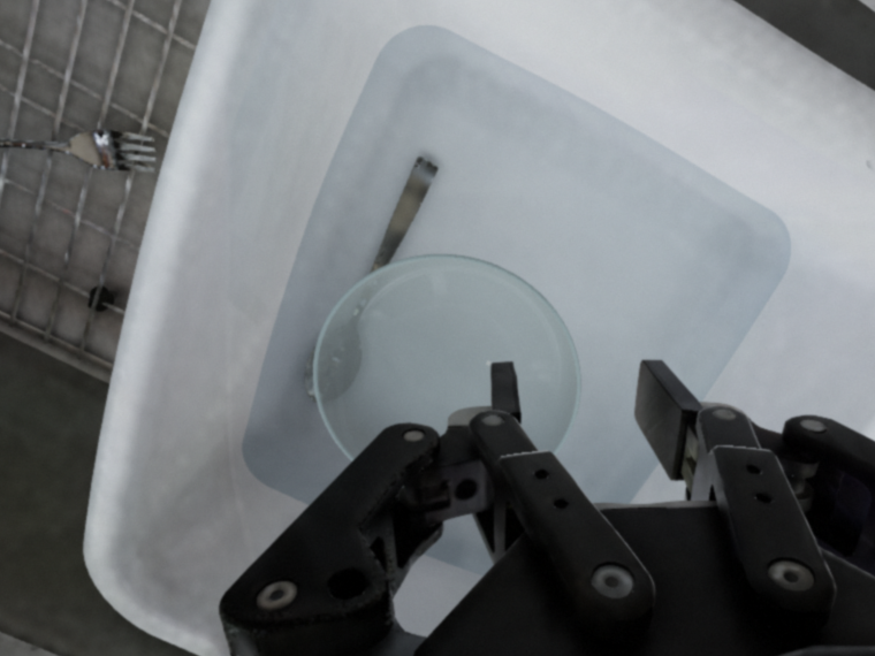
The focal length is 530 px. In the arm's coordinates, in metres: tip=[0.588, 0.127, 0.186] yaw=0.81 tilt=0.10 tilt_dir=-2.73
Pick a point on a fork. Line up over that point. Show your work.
Fork: at (90, 144)
Going straight down, the gripper lands at: (552, 288)
Offset right in the image ≈ -0.313 m
Offset up in the image ≈ 0.085 m
Image right, in the arm's axes = (cos(yaw), sin(yaw)) = (cos(0.81), sin(0.81)) = (0.689, 0.724)
Image up, in the arm's axes = (-sin(yaw), cos(yaw)) = (-0.724, 0.689)
Move = offset right × image right + offset up × image up = -0.313 × (0.689, 0.724) + 0.085 × (-0.724, 0.689) = (-0.277, -0.168) m
New position = tip + move = (0.588, 0.127) + (-0.277, -0.168) = (0.311, -0.041) m
Distance to move = √((-0.277)² + (-0.168)²) = 0.324 m
Lined up already (within 0.02 m)? 0.324 ≥ 0.02, so no
